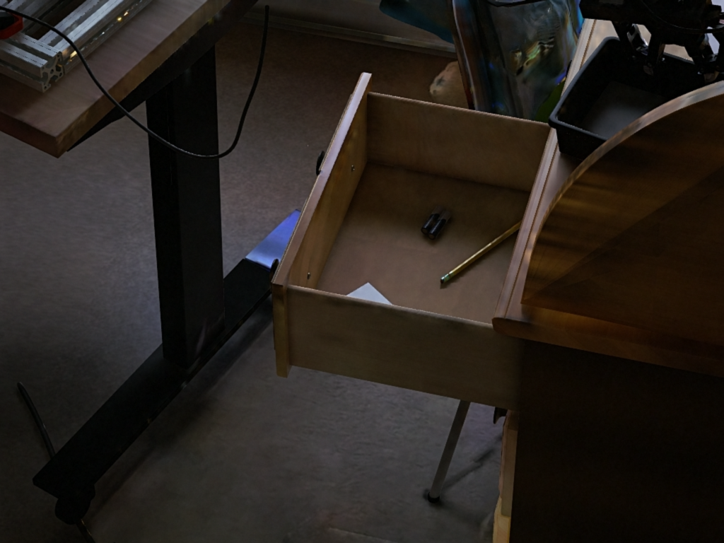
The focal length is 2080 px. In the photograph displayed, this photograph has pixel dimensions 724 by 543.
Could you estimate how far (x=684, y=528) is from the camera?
2289mm

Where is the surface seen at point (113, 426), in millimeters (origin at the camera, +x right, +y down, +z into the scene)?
(-347, 216, 2896)

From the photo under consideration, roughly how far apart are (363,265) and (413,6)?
0.40 m

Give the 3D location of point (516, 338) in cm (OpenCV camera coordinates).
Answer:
(16.1, 7.0, 216.4)

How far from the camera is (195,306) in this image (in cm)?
290.8

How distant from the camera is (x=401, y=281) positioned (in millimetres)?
2362

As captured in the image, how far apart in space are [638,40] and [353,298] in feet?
1.41

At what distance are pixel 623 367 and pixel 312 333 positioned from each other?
13.53 inches

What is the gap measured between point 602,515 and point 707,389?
9.96 inches

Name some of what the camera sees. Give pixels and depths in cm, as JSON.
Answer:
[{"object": "yellow pencil", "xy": [483, 249], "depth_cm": 238.6}]

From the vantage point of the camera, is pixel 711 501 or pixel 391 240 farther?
pixel 391 240

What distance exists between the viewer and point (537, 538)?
93.34 inches

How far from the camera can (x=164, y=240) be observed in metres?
2.80

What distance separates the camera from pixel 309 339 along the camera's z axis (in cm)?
225.6

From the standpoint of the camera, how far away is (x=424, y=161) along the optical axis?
8.134 feet

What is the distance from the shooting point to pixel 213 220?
9.335 feet

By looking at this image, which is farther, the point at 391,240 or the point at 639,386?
the point at 391,240

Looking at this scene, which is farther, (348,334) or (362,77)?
(362,77)
